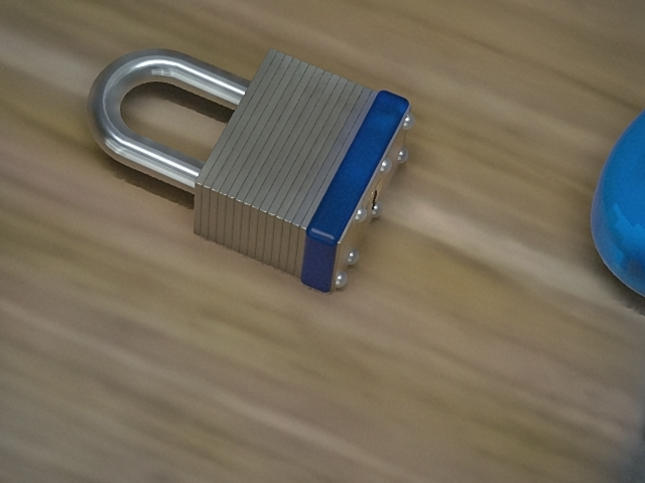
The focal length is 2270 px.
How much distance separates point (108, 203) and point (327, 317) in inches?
2.34

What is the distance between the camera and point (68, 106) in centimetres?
55.2

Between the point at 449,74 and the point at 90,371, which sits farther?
the point at 449,74

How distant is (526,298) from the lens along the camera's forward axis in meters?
0.534

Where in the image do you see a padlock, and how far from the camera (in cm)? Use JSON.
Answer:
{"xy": [340, 135], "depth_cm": 52.4}

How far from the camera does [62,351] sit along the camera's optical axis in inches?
20.44

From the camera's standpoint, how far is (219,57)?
0.562 meters

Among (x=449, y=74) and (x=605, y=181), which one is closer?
(x=605, y=181)

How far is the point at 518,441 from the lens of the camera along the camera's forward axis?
0.515 m

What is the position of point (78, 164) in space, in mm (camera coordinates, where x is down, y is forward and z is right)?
(-18, 544, -59)

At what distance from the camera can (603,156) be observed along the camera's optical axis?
555 mm

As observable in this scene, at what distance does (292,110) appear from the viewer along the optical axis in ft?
1.727

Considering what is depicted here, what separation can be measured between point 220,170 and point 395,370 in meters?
0.061

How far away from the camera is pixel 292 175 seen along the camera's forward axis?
518 mm

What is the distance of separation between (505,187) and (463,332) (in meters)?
0.041

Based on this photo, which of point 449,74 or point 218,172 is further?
point 449,74

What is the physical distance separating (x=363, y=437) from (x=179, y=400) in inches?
1.67

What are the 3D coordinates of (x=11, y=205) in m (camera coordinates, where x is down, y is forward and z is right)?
(-0.008, 0.537, -0.074)
